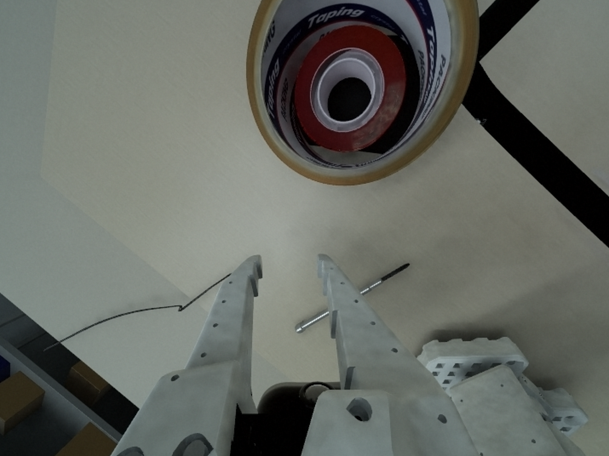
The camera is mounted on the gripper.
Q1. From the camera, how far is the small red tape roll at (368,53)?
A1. about 0.099 m

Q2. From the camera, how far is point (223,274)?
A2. about 0.217 m

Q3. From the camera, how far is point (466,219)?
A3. about 0.143 m

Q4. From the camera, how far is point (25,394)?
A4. about 1.049 m

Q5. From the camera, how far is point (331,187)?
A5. about 0.159 m

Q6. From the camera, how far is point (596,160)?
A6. about 0.117 m

